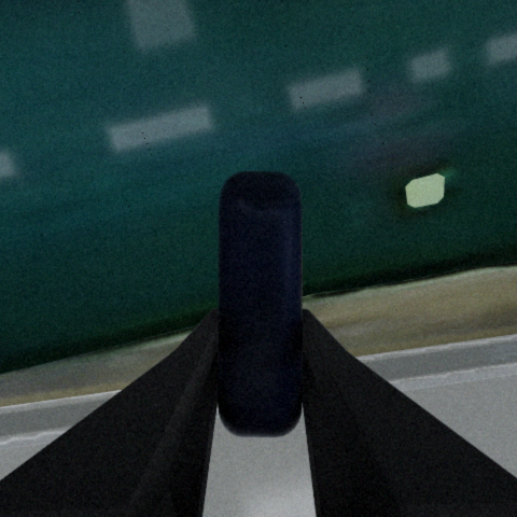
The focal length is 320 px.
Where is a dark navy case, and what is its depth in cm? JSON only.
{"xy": [255, 241], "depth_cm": 9.8}
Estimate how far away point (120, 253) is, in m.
0.199
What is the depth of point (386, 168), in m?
0.203
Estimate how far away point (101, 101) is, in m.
0.198
